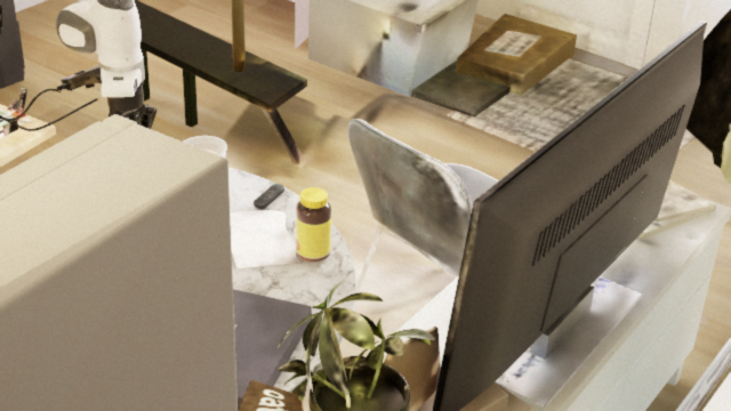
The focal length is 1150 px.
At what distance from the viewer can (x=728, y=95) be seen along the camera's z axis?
326.5 cm

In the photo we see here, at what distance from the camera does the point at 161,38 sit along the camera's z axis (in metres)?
4.314

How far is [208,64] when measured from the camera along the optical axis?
4.146 m

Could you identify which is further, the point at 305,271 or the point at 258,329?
the point at 305,271

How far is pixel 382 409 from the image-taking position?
2057 mm

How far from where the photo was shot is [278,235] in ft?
8.825

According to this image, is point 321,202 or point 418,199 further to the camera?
point 418,199

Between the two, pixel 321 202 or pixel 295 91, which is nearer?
pixel 321 202

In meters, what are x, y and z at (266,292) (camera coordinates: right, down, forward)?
(-0.215, 0.191, 2.511)

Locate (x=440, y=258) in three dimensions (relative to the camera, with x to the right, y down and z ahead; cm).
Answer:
(20.3, 14.4, 312.3)

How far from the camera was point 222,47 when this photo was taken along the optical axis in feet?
14.001

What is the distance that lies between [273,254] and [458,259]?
656 millimetres

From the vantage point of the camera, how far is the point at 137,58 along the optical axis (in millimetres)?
2294

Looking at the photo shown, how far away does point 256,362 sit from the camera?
226.7cm

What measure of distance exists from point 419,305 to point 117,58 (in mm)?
1666

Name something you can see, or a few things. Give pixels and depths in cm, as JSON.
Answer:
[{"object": "white paper", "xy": [256, 231], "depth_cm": 270.3}, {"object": "black remote", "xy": [265, 196], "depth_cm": 280.4}, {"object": "plant pot", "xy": [360, 394], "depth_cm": 208.5}, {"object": "yellow capped jar", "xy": [319, 235], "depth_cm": 256.6}, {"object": "chair", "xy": [416, 198], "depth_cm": 301.5}]

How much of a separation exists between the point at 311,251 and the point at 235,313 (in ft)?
0.893

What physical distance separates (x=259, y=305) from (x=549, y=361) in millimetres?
656
